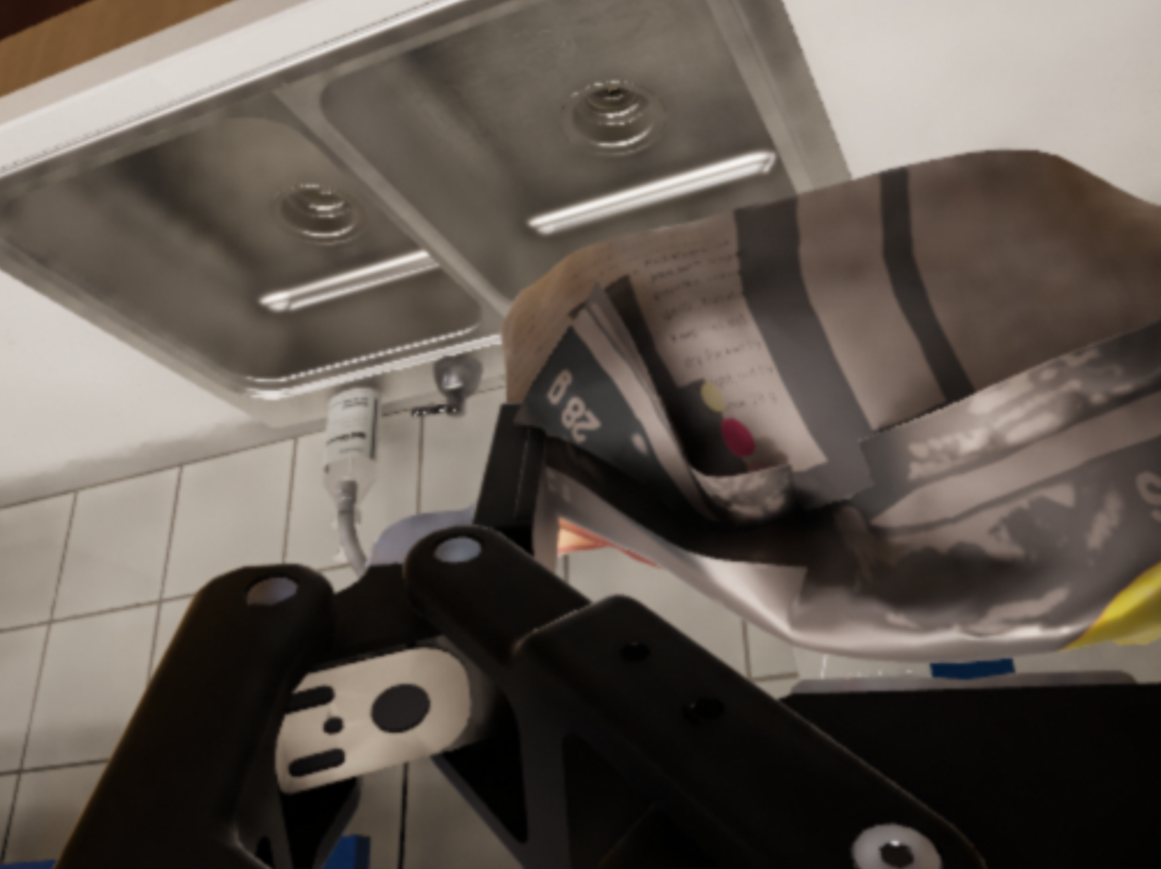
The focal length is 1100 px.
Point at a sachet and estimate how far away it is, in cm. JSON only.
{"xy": [1016, 481], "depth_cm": 12.3}
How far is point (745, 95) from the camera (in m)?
1.128
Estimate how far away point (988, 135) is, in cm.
100.2
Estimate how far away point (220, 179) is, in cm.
123.0
